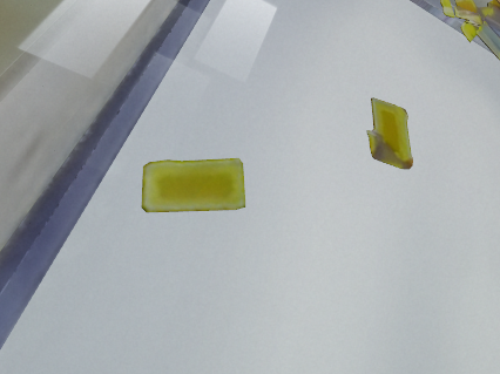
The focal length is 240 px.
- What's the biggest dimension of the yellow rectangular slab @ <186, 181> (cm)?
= 3.7
